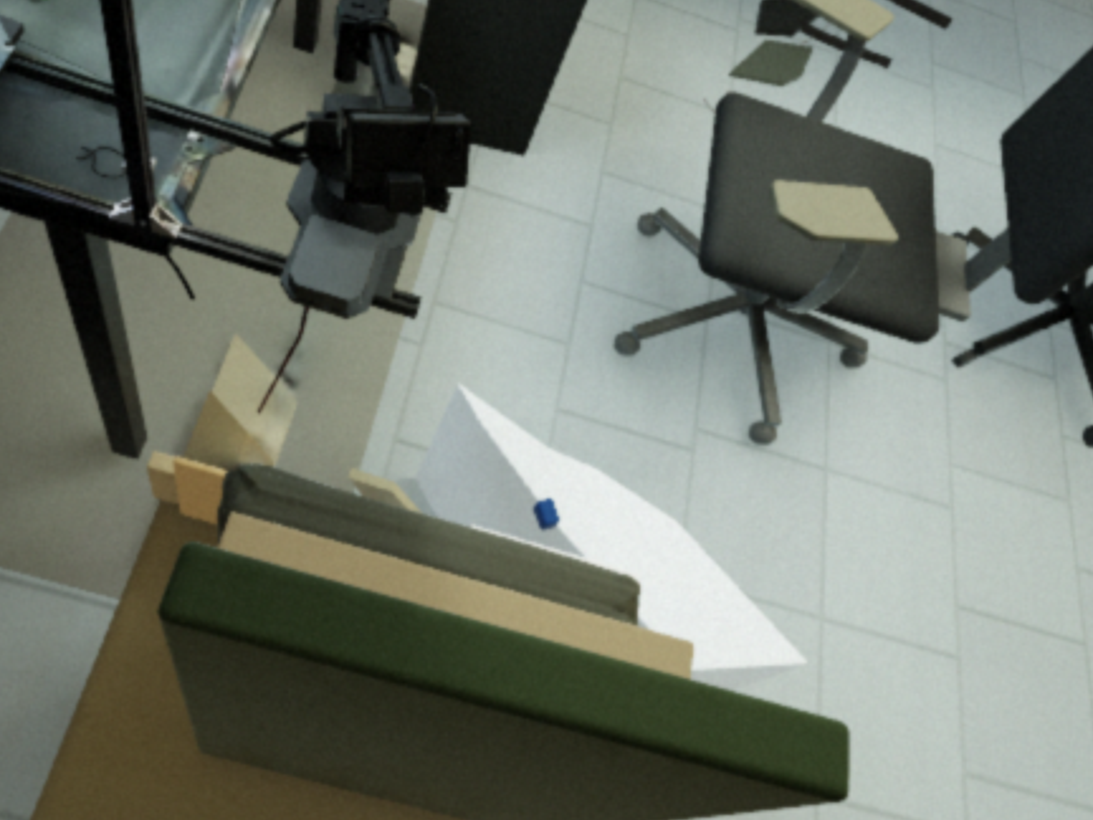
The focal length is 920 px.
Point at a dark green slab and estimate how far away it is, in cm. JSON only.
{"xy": [517, 717], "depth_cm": 44.0}
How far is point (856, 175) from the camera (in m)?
1.824
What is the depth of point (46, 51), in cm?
111.3
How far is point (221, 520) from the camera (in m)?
0.679
